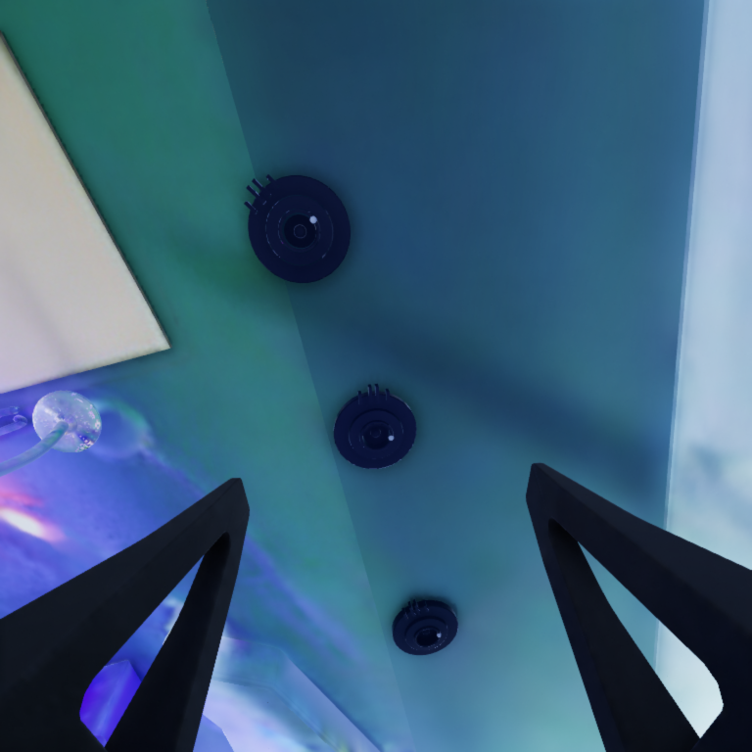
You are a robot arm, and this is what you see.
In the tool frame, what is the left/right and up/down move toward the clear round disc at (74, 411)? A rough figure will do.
left by 0.17 metres / down by 0.04 metres

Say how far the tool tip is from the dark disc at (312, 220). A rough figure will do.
~0.15 metres

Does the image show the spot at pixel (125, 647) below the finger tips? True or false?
true

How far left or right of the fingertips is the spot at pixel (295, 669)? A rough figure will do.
left by 0.07 metres

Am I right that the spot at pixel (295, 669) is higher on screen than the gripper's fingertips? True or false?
false

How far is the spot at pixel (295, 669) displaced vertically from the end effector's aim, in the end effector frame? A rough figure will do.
down by 0.28 metres

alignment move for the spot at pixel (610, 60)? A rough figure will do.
right by 0.12 metres / up by 0.13 metres

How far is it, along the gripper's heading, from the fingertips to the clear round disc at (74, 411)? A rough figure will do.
~0.10 metres

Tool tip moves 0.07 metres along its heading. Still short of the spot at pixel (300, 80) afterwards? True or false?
true

